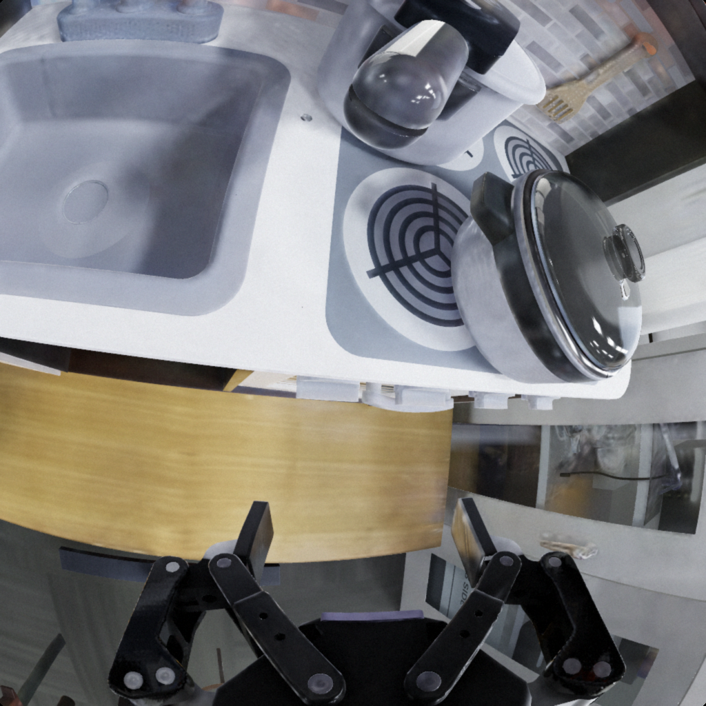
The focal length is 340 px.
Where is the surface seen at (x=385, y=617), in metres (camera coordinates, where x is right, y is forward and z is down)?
(0.009, 0.079, 0.078)

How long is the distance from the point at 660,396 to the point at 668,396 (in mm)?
16

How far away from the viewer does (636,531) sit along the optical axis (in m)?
0.409

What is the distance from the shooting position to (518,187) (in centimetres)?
14.0

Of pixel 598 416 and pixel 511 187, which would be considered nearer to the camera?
pixel 511 187

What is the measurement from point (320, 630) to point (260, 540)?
56 mm

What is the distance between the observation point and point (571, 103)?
8.76 inches

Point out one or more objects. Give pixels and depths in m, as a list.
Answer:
- wooden slotted spatula (560, 102): 0.227 m
- dark pot lid (601, 323): 0.125 m
- grey pot (491, 232): 0.142 m

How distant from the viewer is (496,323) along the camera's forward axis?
158 millimetres

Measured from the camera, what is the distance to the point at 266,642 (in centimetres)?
6.5

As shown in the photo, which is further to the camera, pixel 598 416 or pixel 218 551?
pixel 598 416

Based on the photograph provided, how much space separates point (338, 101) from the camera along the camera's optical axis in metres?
0.156

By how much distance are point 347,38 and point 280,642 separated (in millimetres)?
246

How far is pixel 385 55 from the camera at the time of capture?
7.0 cm

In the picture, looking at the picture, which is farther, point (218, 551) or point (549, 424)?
point (549, 424)

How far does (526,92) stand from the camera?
0.119m

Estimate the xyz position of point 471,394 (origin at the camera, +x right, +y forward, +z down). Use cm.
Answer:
(9.5, 26.2, 3.3)
